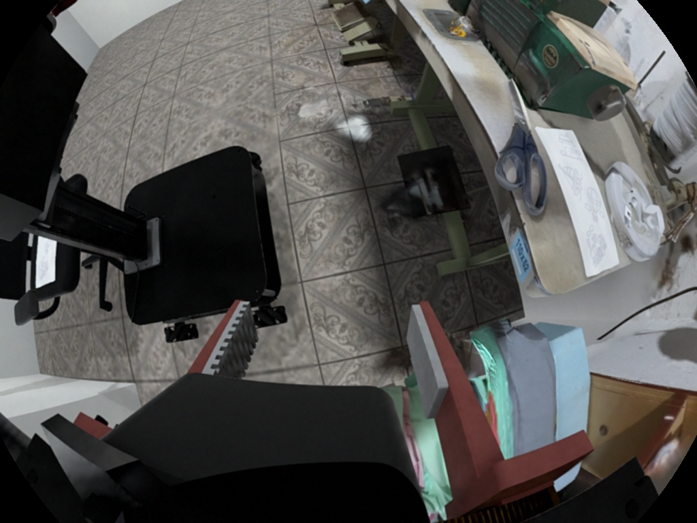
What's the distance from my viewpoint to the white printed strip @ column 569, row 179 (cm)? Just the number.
26.6
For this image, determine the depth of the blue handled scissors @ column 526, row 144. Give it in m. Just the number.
0.265
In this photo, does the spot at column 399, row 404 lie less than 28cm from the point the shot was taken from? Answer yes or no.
no
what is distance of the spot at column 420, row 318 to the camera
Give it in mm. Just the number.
93
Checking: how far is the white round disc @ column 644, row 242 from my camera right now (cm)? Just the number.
23.5
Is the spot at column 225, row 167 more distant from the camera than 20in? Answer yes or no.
yes
